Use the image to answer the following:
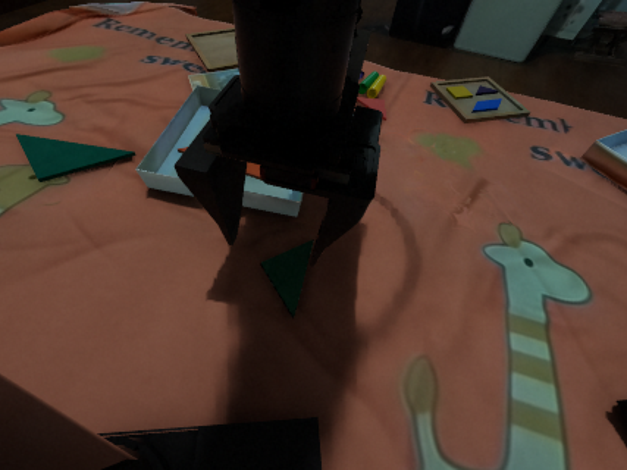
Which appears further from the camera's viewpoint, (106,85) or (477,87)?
(477,87)

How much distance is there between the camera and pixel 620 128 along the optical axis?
1.382 feet

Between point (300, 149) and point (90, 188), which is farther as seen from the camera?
point (90, 188)

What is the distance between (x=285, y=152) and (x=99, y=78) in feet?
1.40

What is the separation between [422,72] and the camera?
1.45 meters

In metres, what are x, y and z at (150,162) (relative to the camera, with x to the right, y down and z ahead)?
(-0.170, -0.075, 0.277)

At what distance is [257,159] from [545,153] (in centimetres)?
41.4

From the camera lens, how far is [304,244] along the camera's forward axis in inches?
10.41

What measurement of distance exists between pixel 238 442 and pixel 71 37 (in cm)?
66.6

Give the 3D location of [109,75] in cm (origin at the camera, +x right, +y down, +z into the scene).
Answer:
(-30.3, -23.5, 39.1)

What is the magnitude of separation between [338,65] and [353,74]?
67mm

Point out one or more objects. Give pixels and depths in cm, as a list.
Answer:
- small wooden tray (460, 109): 41.4 cm
- green triangle tile (291, 266): 24.7 cm
- bedspread (72, 87): 36.4 cm

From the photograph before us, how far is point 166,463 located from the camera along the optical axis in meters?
0.13

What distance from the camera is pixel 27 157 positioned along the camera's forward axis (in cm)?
26.2

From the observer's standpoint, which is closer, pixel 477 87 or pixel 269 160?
pixel 269 160

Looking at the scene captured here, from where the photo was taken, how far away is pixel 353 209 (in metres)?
0.15

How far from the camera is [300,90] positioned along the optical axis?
129mm

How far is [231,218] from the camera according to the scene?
0.20 m
